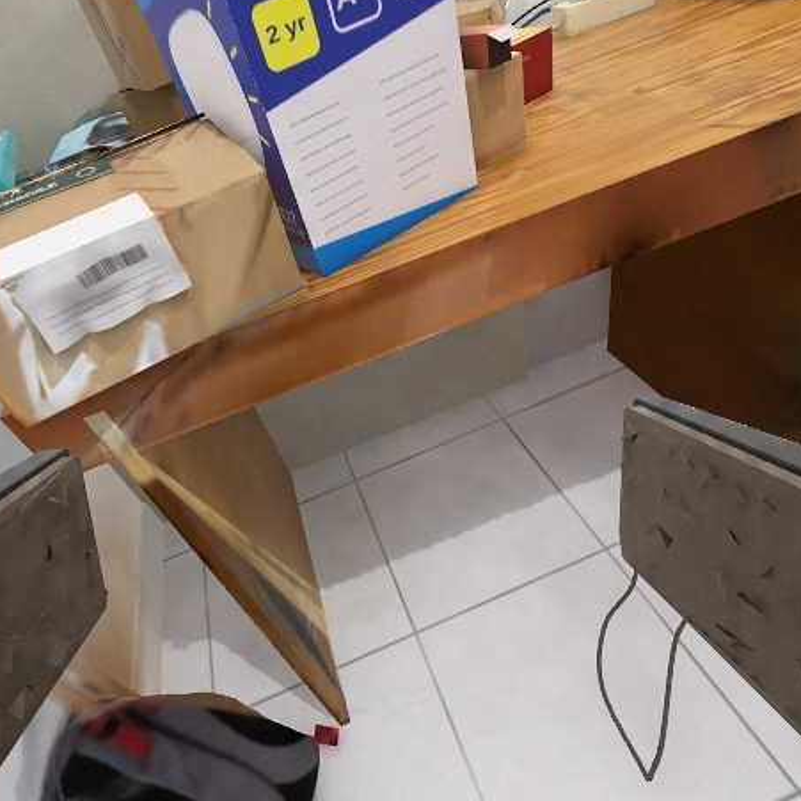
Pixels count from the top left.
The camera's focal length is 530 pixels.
Which way, up or down in the wrist camera picture, should the jaws move so they point straight at the taped brown parcel box at (39, 299)?
[a] up [b] down
Answer: a
To get my fingers lined up with the taped brown parcel box at (39, 299), which way and how far do I move sideways?
[a] 193 millimetres to the left [b] 193 millimetres to the right
Answer: a
Left/right offset of pixel (364, 86) with respect to the end effector?
[a] 21 millimetres to the left [b] 21 millimetres to the right
Answer: b
Does pixel (84, 238) lie left or right of the jaws?
[a] right [b] left
Answer: b
